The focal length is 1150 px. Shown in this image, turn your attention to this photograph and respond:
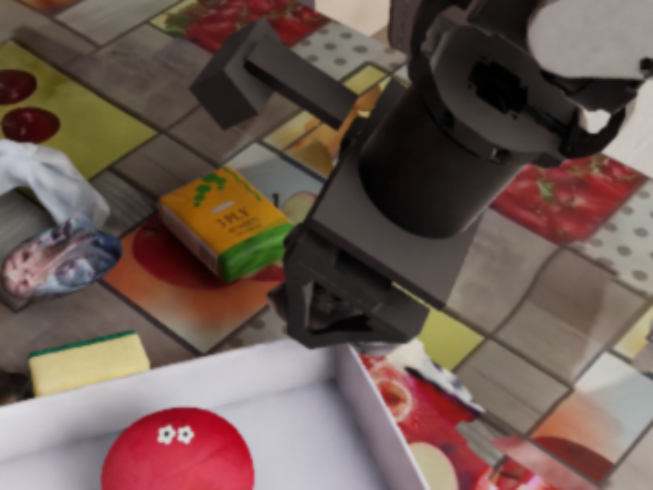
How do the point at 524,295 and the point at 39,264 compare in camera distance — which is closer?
the point at 39,264

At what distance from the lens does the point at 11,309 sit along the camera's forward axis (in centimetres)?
66.5

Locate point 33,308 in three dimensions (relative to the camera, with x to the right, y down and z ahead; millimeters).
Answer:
(-172, 37, 667)

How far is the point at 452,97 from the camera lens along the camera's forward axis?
43.8 centimetres

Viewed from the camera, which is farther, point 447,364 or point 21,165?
point 21,165

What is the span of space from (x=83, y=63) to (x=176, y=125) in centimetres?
10.3

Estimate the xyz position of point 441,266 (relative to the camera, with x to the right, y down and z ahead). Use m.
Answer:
(0.048, 0.009, 0.480)

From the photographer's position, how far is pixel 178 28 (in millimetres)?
869

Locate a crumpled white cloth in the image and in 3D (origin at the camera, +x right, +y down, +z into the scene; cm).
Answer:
(63, 185), at (-16.3, -3.7, 70.3)

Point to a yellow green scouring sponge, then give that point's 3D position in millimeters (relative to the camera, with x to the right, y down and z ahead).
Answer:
(90, 353), at (-122, 56, 588)

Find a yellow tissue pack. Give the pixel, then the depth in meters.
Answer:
(247, 236), 0.678 meters

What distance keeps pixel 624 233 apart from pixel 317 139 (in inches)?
8.20

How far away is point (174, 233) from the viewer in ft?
2.316

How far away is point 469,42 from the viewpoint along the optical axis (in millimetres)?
461

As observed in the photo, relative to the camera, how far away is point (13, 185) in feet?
2.349

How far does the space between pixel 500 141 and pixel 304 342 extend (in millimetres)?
163

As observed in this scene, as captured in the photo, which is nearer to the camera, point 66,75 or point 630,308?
point 630,308

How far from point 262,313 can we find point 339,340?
0.142m

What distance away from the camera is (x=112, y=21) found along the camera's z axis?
87.5cm

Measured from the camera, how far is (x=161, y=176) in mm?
749
